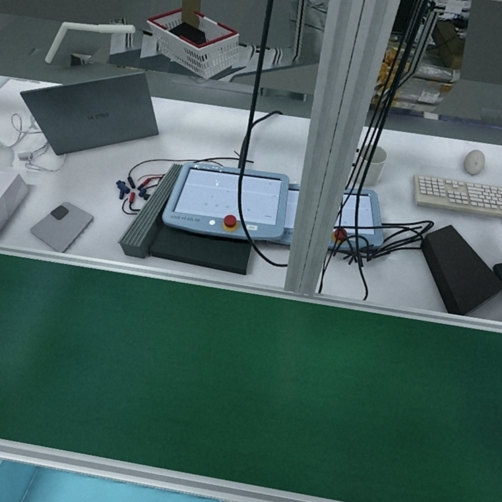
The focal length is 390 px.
Does the laptop seen at (65, 119) surpass 0.2 m in width?
Answer:
yes
Distance of the black rectangular slab seen at (223, 257) from the lens? [metres] Digits only.
Answer:
0.943
How far apart are the keyboard seen at (463, 191) and the laptop seen at (65, 119) in real space, point to point? [metres] Digits only.
Answer:
1.145
